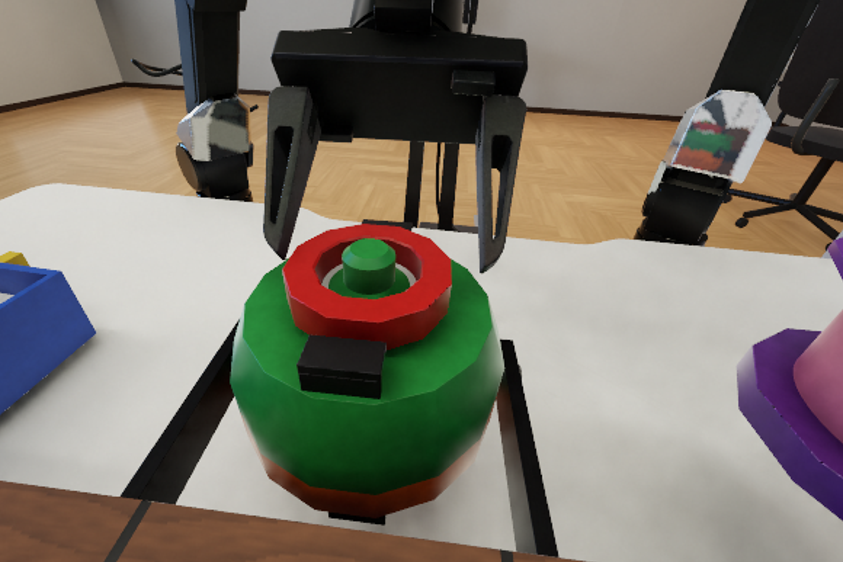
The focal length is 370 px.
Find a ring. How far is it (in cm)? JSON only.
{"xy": [419, 250], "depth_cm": 15.0}
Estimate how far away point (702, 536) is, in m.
0.20
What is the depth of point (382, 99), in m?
0.17
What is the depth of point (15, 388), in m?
0.24
